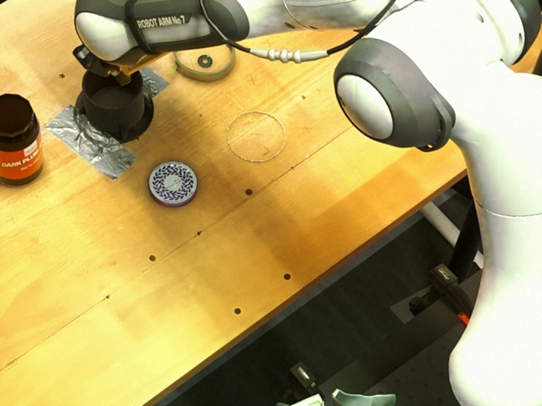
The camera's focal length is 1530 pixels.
**Question:** Where along the depth axis is point (x=523, y=289), counting from the camera?
**Answer:** 1.44 meters

**Question:** Where along the depth axis is point (x=441, y=207), counting from the camera?
**Answer:** 3.01 meters

**Question:** Where along the depth axis is point (x=457, y=347), counting from the camera?
**Answer:** 1.50 meters

**Question:** Where along the depth axis is point (x=168, y=39), counting from the camera?
**Answer:** 1.57 meters

**Question:** Where along the depth axis is point (x=508, y=275), counting from the camera?
**Answer:** 1.44 meters

**Question:** Where along the depth axis is point (x=311, y=295), counting from the camera?
**Answer:** 2.90 meters

**Question:** Guess how far point (x=270, y=149) is from the lens.
**Answer:** 2.05 meters

